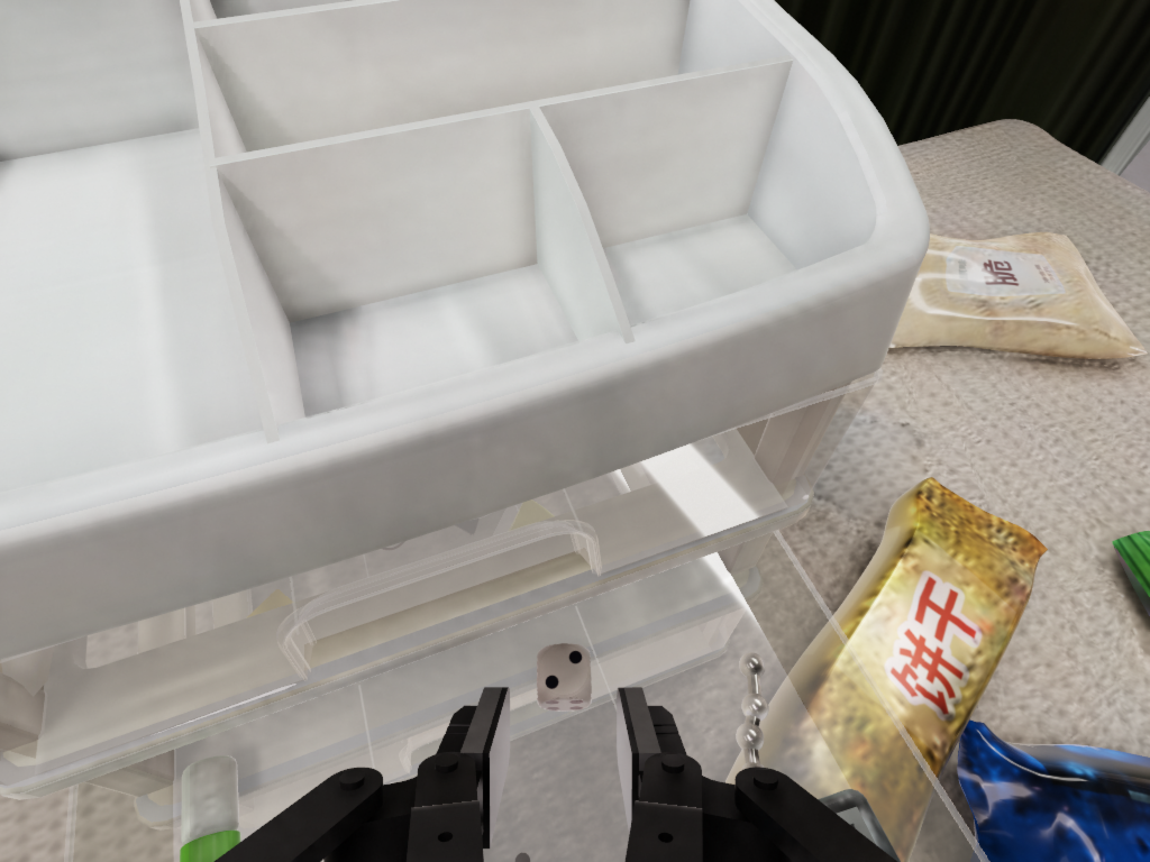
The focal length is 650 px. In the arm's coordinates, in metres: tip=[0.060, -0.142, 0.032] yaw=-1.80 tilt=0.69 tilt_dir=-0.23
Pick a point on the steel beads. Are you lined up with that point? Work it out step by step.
Steel beads: at (747, 741)
Spot straight below the gripper: (563, 754)
Error right in the image ~ 0.055 m
Error up in the image ~ 0.003 m
Image right, in the arm's axes = (cos(yaw), sin(yaw)) = (cos(-1.80), sin(-1.80)) = (-0.227, -0.974)
Image up, in the arm's axes = (-sin(yaw), cos(yaw)) = (0.974, -0.227)
Move = error right * image right + error up * image up = 0.055 * (-0.227, -0.974) + 0.003 * (0.974, -0.227) = (-0.010, -0.054) m
Target = tip + move = (0.060, -0.142) + (-0.010, -0.054) = (0.050, -0.196) m
Distance to move = sqrt((-0.010)**2 + (-0.054)**2) = 0.055 m
Lined up (within 0.02 m)? 0.055 >= 0.02, so no
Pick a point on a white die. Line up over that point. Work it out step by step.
White die: at (562, 685)
Spot straight below the gripper: (563, 754)
Error right in the image ~ -0.001 m
Error up in the image ~ 0.016 m
Image right, in the arm's axes = (cos(yaw), sin(yaw)) = (cos(-1.80), sin(-1.80)) = (-0.227, -0.974)
Image up, in the arm's axes = (-sin(yaw), cos(yaw)) = (0.974, -0.227)
Move = error right * image right + error up * image up = -0.001 * (-0.227, -0.974) + 0.016 * (0.974, -0.227) = (0.016, -0.003) m
Target = tip + move = (0.060, -0.142) + (0.016, -0.003) = (0.076, -0.145) m
Distance to move = sqrt(0.016**2 + (-0.003)**2) = 0.016 m
Lined up before moving (within 0.02 m)? 0.016 < 0.02, so yes
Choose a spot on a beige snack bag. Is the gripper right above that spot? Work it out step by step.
Beige snack bag: at (967, 283)
Spot straight below the gripper: (563, 754)
Error right in the image ~ 0.247 m
Error up in the image ~ 0.276 m
Image right, in the arm's axes = (cos(yaw), sin(yaw)) = (cos(-1.80), sin(-1.80)) = (-0.227, -0.974)
Image up, in the arm's axes = (-sin(yaw), cos(yaw)) = (0.974, -0.227)
Move = error right * image right + error up * image up = 0.247 * (-0.227, -0.974) + 0.276 * (0.974, -0.227) = (0.213, -0.303) m
Target = tip + move = (0.060, -0.142) + (0.213, -0.303) = (0.273, -0.445) m
Distance to move = sqrt(0.213**2 + (-0.303)**2) = 0.370 m
Lined up (within 0.02 m)? 0.370 >= 0.02, so no
